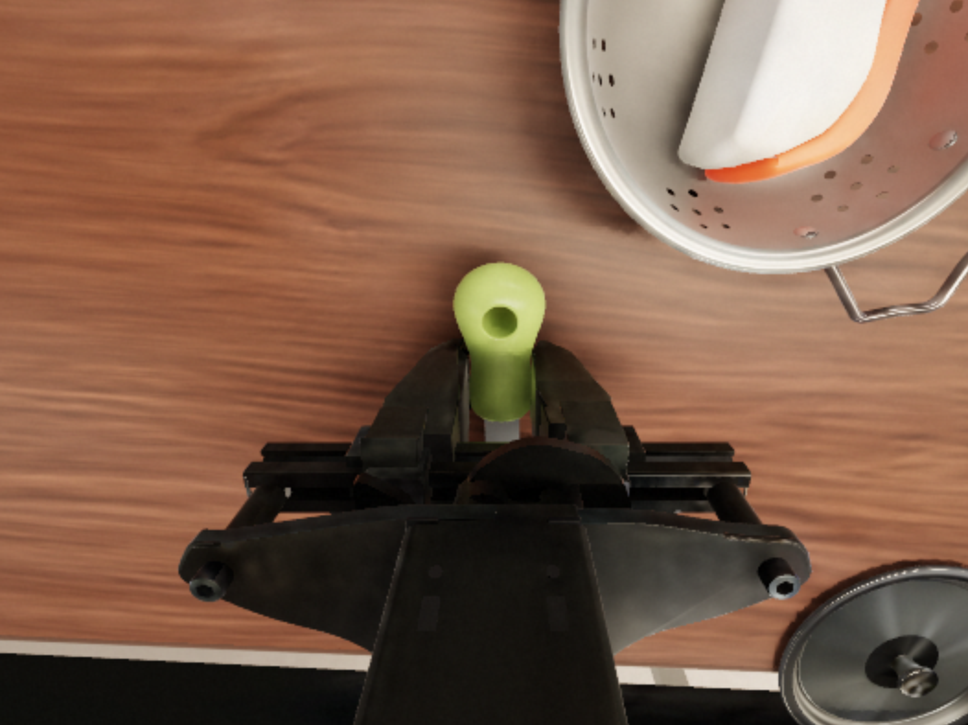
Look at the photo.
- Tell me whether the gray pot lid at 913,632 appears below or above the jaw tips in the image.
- The gray pot lid at 913,632 appears below the jaw tips in the image.
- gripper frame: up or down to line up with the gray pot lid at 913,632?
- You'd move down.
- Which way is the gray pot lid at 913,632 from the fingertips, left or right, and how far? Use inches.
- 6.4 inches right, more or less.
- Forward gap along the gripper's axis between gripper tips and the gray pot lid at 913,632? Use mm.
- About 6 millimeters, forward only.
